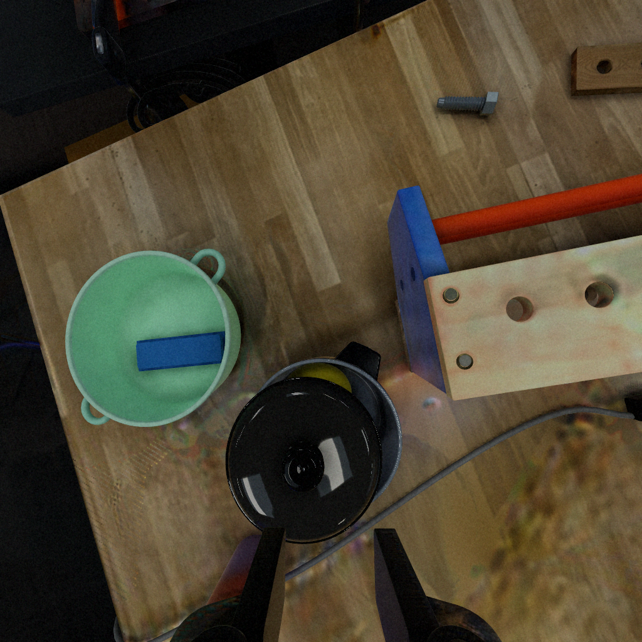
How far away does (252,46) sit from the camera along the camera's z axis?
0.427 metres

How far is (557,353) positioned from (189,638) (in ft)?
0.608

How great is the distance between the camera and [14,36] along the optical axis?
324 millimetres

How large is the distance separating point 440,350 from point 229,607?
14.0cm

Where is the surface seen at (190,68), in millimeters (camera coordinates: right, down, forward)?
(-149, -288, 322)

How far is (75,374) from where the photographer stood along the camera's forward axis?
0.253 m

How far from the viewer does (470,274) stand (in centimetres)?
15.8

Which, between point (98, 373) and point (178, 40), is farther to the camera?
point (178, 40)

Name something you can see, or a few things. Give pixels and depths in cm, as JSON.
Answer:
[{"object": "blue toy brick", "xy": [174, 350], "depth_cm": 28.4}, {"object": "grey bolt", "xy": [460, 101], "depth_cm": 27.0}, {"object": "grey cable", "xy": [634, 414], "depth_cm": 24.8}, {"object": "wooden block", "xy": [618, 66], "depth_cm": 25.9}, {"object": "black pot lid", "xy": [315, 454], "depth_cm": 19.2}, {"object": "green bowl", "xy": [183, 298], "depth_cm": 30.1}]

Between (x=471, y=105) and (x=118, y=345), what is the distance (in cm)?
42.6

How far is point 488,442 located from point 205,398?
25.8 centimetres

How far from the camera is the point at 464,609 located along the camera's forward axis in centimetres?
6.4

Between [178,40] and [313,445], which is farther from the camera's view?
[178,40]

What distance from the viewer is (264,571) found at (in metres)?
0.071

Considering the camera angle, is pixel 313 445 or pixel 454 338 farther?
pixel 313 445

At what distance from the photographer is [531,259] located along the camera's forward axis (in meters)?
0.155

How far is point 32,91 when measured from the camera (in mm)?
316

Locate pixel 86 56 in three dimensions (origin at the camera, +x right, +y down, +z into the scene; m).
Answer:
(-0.259, -0.292, 0.312)
